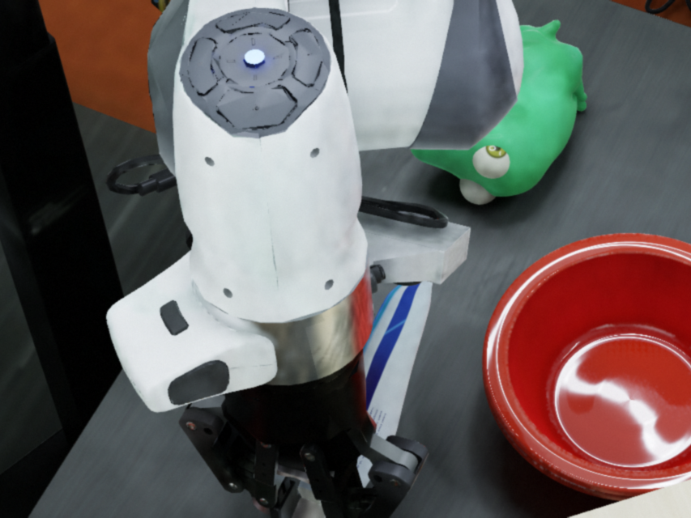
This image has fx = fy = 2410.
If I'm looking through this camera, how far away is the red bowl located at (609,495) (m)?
1.35 m
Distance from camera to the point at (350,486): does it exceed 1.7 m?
no
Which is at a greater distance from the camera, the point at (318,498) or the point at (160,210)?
the point at (160,210)
